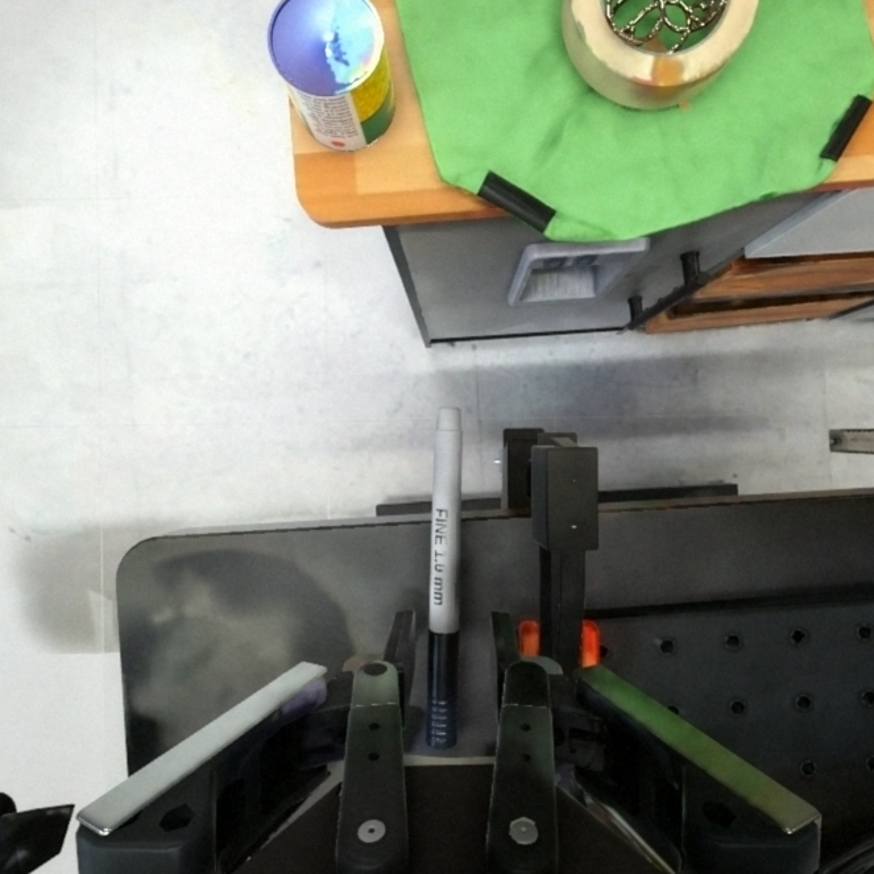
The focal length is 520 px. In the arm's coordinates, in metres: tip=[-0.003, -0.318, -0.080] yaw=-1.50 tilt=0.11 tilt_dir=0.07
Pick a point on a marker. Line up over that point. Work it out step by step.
Marker: at (446, 522)
Going straight down, the gripper lands at: (452, 628)
Error right in the image ~ -0.003 m
Error up in the image ~ 0.041 m
Image right, in the arm's axes = (cos(yaw), sin(yaw)) = (cos(-1.50), sin(-1.50)) = (0.071, -0.997)
Image up, in the arm's axes = (-sin(yaw), cos(yaw)) = (0.997, 0.071)
Move = error right * image right + error up * image up = -0.003 * (0.071, -0.997) + 0.041 * (0.997, 0.071) = (0.041, 0.006) m
Goal = tip + move = (-0.003, -0.318) + (0.041, 0.006) = (0.038, -0.312) m
Length of the move = sqrt(0.041**2 + 0.006**2) = 0.041 m
Lined up already (within 0.02 m)? 0.041 >= 0.02, so no
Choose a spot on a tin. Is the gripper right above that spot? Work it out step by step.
Tin: at (305, 44)
Going straight down, the gripper lands at: (452, 628)
Error right in the image ~ -0.082 m
Error up in the image ~ 0.294 m
Image right, in the arm's axes = (cos(yaw), sin(yaw)) = (cos(-1.50), sin(-1.50)) = (0.071, -0.997)
Image up, in the arm's axes = (-sin(yaw), cos(yaw)) = (0.997, 0.071)
Move = error right * image right + error up * image up = -0.082 * (0.071, -0.997) + 0.294 * (0.997, 0.071) = (0.287, 0.103) m
Goal = tip + move = (-0.003, -0.318) + (0.287, 0.103) = (0.284, -0.215) m
Length of the move = sqrt(0.287**2 + 0.103**2) = 0.305 m
Lined up (within 0.02 m)? 0.305 >= 0.02, so no
